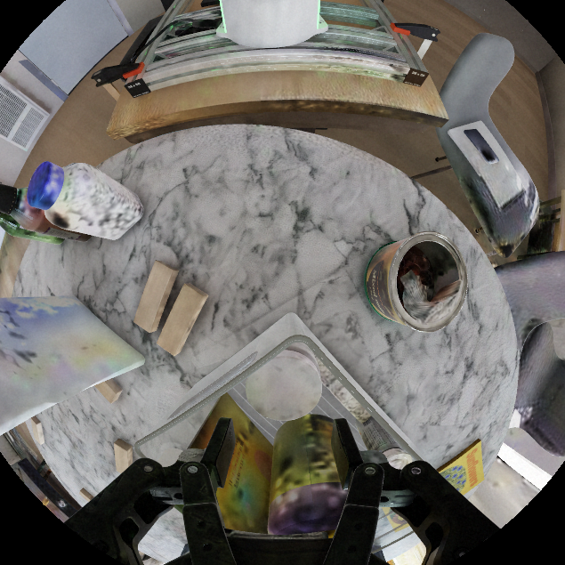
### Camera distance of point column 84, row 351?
I'd estimate 6.8 in.

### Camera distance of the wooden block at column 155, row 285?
I'd estimate 8.7 in.

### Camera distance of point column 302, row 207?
I'd estimate 9.2 in.

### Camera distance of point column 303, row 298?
I'd estimate 9.3 in.

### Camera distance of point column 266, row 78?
I'd estimate 10.2 in.

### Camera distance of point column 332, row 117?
I'd estimate 12.6 in.

